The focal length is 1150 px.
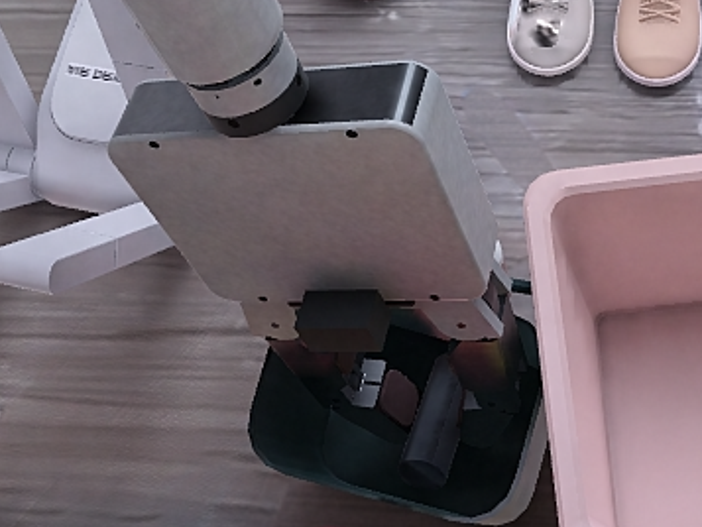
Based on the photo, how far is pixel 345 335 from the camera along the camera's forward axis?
1.883ft

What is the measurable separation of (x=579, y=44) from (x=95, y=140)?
0.353 metres

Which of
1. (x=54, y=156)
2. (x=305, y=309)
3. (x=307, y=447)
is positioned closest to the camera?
(x=305, y=309)

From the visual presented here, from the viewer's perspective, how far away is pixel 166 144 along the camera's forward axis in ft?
1.711

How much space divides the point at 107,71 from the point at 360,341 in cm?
36.6

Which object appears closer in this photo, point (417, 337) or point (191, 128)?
point (191, 128)

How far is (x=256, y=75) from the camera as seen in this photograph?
47.5 centimetres

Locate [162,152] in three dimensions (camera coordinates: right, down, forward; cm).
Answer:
(-8.3, -4.9, 52.7)

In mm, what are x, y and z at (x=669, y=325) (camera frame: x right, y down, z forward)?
(217, 42, 763)

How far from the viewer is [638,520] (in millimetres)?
727

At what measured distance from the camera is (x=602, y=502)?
66.6cm

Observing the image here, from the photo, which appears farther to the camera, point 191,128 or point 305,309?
point 305,309

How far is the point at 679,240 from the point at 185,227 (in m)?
0.293

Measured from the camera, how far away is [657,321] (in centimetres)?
76.6

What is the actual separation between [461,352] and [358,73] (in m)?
0.179

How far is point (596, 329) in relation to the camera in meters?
0.773

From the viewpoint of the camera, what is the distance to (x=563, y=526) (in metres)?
0.558
